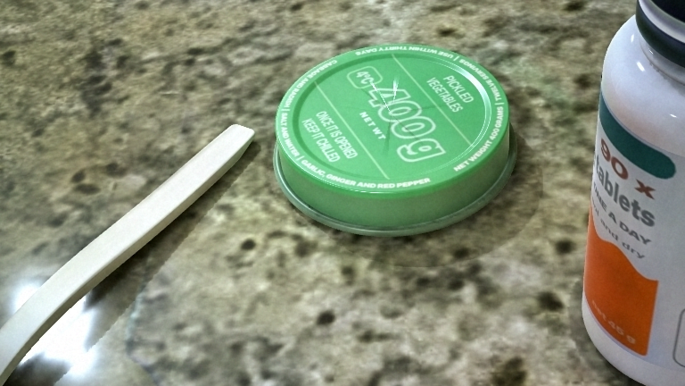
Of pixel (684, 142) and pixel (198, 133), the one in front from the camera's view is pixel (684, 142).
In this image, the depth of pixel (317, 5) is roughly 40 centimetres.
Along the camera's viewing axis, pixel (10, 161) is 35 centimetres out.
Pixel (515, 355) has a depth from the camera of 27 centimetres.
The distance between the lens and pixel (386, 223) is 30 centimetres.
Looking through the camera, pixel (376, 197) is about 30 centimetres away.
